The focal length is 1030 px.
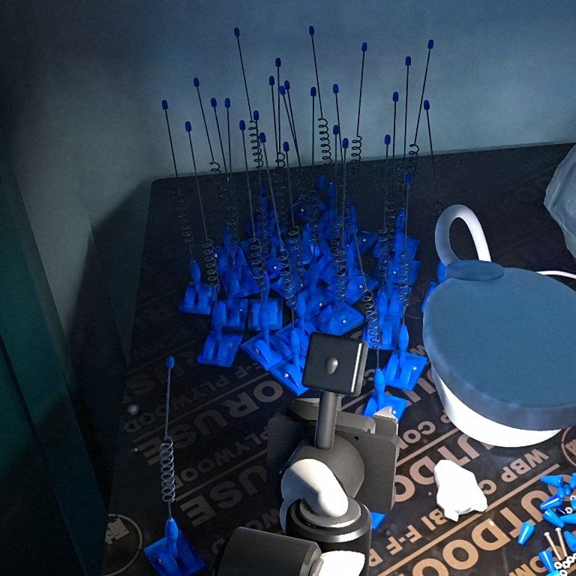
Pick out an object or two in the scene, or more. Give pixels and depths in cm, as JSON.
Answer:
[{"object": "blue toy", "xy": [379, 382], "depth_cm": 91.2}, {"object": "white desk lamp", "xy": [527, 364], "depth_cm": 57.6}]

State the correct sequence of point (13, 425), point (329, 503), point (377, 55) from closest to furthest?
1. point (329, 503)
2. point (13, 425)
3. point (377, 55)

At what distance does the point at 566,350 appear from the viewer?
0.583 meters

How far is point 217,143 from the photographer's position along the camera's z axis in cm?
126.8

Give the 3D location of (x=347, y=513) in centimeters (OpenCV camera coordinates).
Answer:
(4.0, 15.0, 68.6)

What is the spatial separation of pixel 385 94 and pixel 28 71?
1.354 feet

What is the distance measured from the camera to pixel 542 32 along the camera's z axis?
1.182 meters

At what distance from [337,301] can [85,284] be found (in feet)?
1.323

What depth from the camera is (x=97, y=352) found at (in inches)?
52.17

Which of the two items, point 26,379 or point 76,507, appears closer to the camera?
point 26,379

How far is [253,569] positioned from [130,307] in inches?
33.24

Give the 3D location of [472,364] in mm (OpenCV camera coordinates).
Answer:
(103, 43, 579)

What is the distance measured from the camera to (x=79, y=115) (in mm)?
1237

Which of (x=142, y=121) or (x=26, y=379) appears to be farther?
(x=142, y=121)

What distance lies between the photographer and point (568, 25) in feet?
3.859

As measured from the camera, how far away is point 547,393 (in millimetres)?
556

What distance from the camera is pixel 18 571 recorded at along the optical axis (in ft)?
4.085

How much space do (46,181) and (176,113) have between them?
0.613ft
